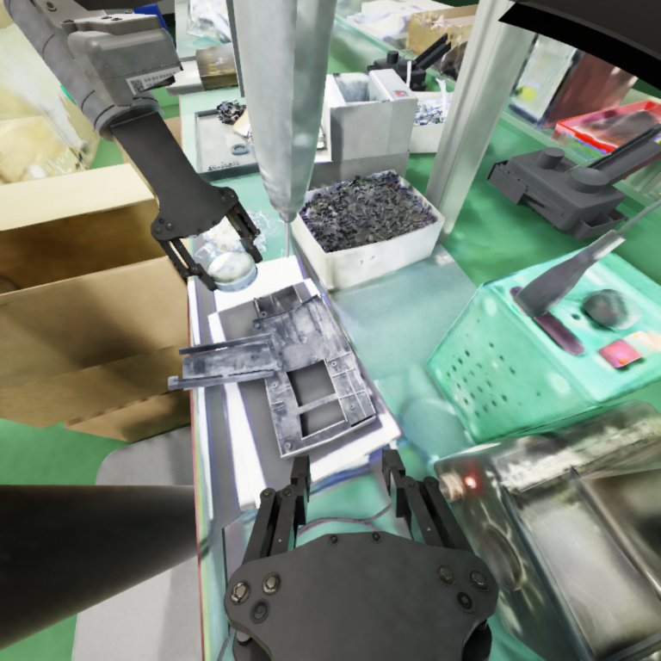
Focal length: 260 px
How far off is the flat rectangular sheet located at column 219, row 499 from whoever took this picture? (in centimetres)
Depth: 24.1 centimetres.

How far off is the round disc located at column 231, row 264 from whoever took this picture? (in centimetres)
Depth: 28.7 centimetres.

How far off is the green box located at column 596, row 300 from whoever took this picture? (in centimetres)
Depth: 16.1 centimetres.

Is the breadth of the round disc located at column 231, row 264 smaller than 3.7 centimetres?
no

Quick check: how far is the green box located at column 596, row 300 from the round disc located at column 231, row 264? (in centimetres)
The distance is about 30.8 centimetres.

